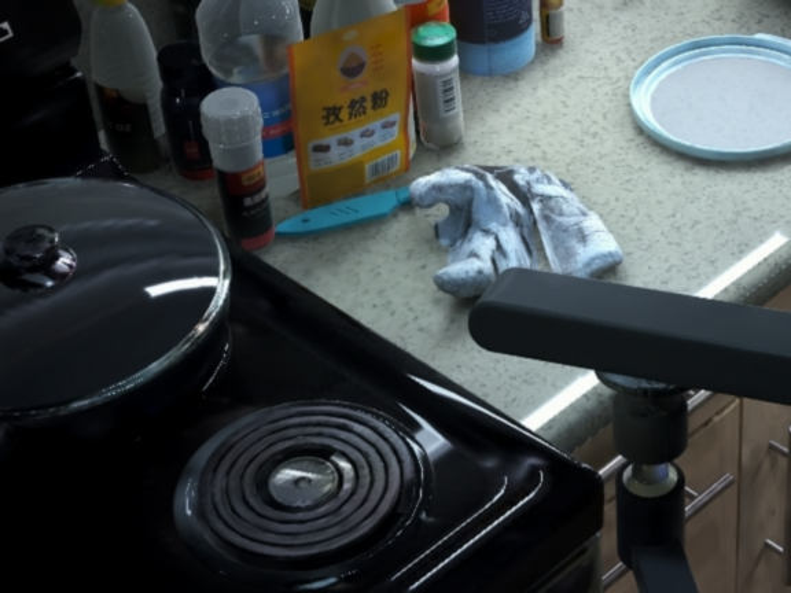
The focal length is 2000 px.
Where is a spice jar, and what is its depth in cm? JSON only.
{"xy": [444, 87], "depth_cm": 174.3}
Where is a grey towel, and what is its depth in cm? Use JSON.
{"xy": [492, 232], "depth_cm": 164.6}
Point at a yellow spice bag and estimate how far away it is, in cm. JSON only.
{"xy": [328, 118], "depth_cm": 168.0}
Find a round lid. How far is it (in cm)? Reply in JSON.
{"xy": [742, 85], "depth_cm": 184.1}
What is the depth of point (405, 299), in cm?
163.1
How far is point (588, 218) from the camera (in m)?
1.666
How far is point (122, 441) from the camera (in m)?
1.436
